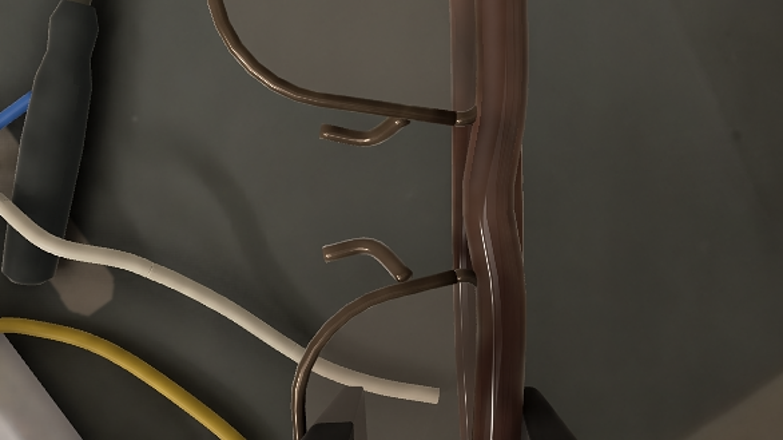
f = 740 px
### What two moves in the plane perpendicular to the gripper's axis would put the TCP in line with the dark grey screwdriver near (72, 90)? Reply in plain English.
It's 81 millimeters to the left and 25 millimeters up in the gripper's frame.

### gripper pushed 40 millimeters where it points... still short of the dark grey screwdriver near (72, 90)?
yes

